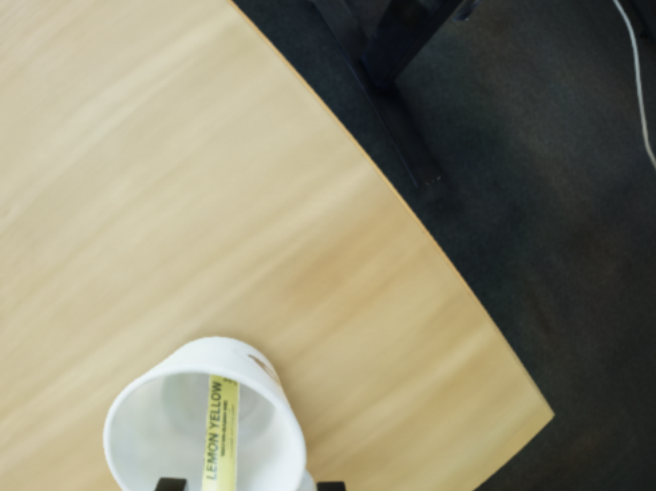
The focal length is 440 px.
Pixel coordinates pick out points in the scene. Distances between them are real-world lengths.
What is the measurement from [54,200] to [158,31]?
134 millimetres

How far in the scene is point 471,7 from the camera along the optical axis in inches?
13.70

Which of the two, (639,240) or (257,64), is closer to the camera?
(257,64)

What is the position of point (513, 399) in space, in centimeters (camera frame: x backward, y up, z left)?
(-29.9, -11.7, -14.2)

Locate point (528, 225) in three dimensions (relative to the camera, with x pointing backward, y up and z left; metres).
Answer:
(-1.089, 0.044, -0.538)

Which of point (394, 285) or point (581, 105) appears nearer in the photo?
point (394, 285)

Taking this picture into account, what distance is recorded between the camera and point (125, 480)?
0.177 metres

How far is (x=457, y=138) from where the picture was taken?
104.8 cm

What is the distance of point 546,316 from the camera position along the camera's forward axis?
3.652 ft

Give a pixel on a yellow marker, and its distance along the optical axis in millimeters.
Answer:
(218, 427), 212 millimeters

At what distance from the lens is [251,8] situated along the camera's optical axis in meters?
0.959

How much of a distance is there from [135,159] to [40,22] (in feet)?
0.448

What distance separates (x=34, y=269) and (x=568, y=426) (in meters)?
1.427

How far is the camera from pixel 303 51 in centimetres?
98.4

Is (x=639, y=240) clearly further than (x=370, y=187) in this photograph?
Yes

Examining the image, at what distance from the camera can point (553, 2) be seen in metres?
1.079

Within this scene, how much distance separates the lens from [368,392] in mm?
282

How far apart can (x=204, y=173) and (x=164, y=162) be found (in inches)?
1.06
